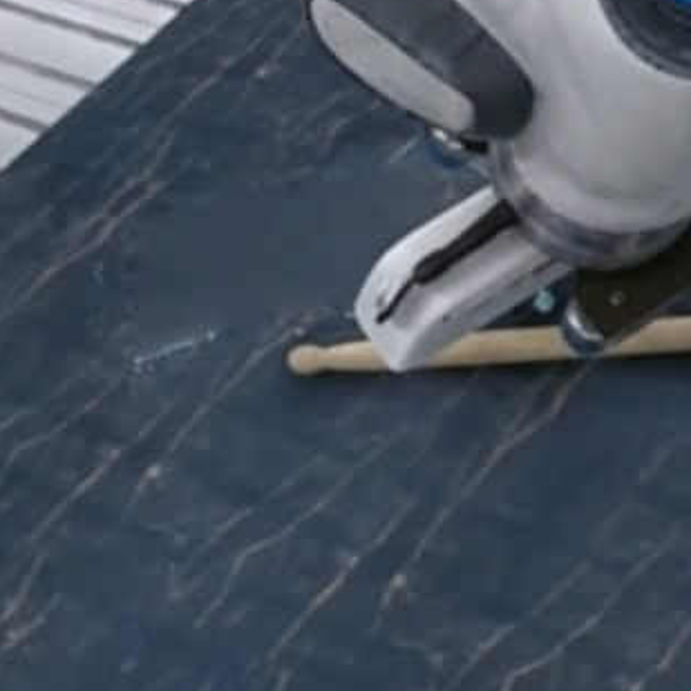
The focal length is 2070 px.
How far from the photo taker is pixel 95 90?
3.954 ft

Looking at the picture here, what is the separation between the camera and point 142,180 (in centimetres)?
113.5

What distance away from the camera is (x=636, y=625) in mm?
843

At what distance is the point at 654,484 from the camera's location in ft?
2.930

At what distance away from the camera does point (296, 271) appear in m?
1.050

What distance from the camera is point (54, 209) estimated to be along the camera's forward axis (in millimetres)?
1136

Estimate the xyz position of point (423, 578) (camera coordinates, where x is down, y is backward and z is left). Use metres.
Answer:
(0.100, -0.890, -0.034)

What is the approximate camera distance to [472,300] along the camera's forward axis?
82.1cm

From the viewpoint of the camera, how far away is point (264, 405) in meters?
0.988

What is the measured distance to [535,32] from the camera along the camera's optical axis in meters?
0.682
